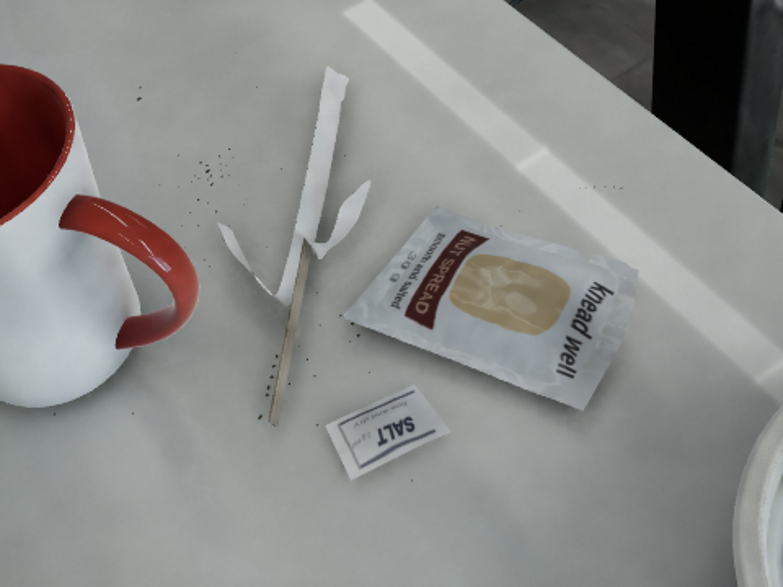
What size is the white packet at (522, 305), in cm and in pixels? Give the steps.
Actual span: about 9.5 cm
Opposite edges: (393, 257), (621, 343)
Apparent span = sqrt((621 - 393)^2 + (343 - 257)^2) = 244 px
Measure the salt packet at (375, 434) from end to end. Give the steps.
Actual span: about 3.9 cm
Opposite edges: (338, 453), (432, 406)
Apparent span = sqrt((432 - 338)^2 + (453 - 406)^2) = 105 px
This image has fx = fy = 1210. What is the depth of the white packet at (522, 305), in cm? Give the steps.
Depth = focal length * actual span / apparent span = 1210 * 9.5 / 244 = 47.1 cm
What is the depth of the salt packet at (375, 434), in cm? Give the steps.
Depth = focal length * actual span / apparent span = 1210 * 3.9 / 105 = 44.9 cm
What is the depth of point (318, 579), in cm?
41.4
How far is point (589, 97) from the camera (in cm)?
52.6
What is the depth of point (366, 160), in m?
0.529
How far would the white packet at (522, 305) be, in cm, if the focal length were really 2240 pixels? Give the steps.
Depth = focal length * actual span / apparent span = 2240 * 9.5 / 244 = 87.2 cm
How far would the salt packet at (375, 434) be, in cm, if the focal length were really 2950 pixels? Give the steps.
Depth = focal length * actual span / apparent span = 2950 * 3.9 / 105 = 109.6 cm
